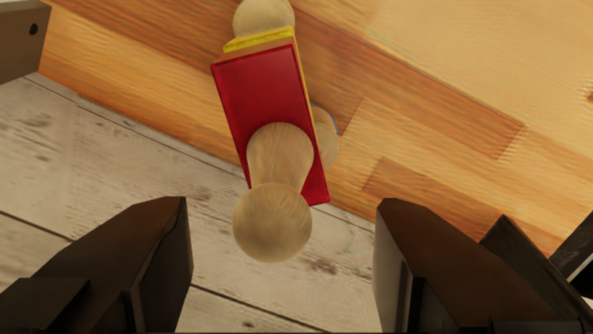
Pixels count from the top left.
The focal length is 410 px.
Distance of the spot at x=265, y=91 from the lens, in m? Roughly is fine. 0.14
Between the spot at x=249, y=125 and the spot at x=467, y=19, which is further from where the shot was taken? spot at x=467, y=19
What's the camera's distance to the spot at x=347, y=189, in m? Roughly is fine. 0.29
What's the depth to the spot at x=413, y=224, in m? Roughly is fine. 0.08
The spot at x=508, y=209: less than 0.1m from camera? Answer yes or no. No
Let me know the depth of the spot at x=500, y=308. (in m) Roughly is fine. 0.06
